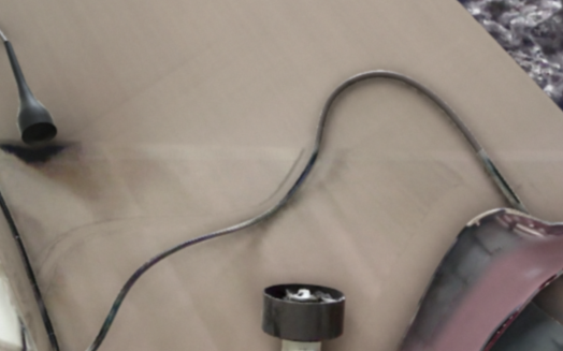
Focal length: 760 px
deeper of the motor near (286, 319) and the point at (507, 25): the point at (507, 25)
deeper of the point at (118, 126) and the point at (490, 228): the point at (118, 126)
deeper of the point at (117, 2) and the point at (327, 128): the point at (117, 2)
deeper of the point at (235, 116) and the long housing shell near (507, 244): the point at (235, 116)
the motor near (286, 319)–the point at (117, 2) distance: 35 centimeters
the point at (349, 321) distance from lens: 50 centimeters
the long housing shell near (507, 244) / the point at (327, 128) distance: 16 centimeters
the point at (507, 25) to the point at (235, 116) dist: 94 centimeters
